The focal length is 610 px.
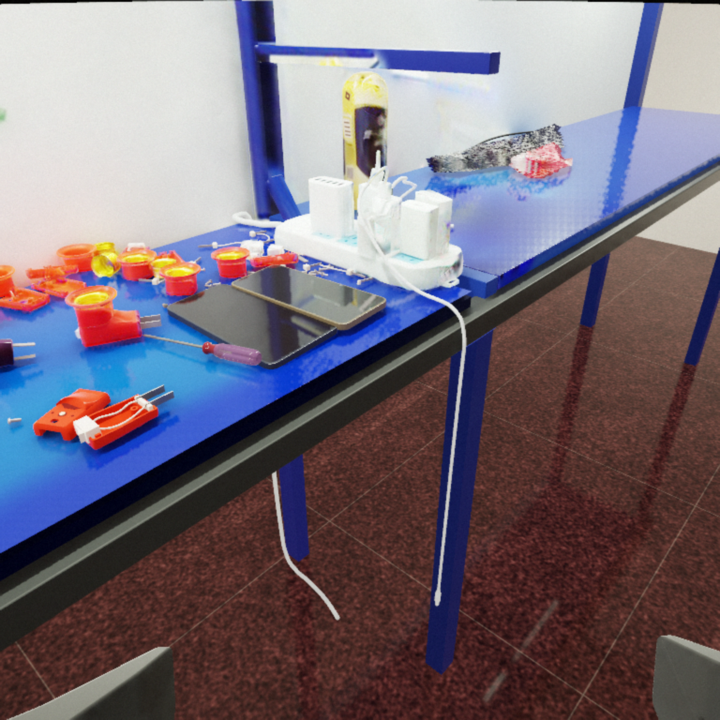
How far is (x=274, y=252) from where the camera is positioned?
2.449 feet

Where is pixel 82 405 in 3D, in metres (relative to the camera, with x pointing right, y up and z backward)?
(-0.208, -0.034, -0.455)

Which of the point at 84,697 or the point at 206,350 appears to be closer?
the point at 84,697

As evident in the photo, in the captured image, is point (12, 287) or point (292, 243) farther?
point (292, 243)

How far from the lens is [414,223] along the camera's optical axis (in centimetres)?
66.0

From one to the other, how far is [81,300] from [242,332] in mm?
147

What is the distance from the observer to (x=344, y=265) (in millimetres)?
715

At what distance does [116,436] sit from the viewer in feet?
1.422

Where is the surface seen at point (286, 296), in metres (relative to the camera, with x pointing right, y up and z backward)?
(-0.075, 0.065, -0.622)

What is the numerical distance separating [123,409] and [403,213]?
366 millimetres

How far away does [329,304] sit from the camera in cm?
60.7

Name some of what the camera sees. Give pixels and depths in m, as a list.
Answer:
- red lamp socket (229,265): 0.684 m
- black phone (209,312): 0.600 m
- white usb charger (324,214): 0.735 m
- long white charging cable (437,600): 0.841 m

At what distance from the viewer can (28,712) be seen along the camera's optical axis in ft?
0.256

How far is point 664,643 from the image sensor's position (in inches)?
4.26

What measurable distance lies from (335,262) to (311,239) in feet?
0.146

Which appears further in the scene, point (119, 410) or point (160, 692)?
point (119, 410)

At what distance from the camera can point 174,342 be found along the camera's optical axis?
1.812ft

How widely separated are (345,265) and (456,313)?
159 mm
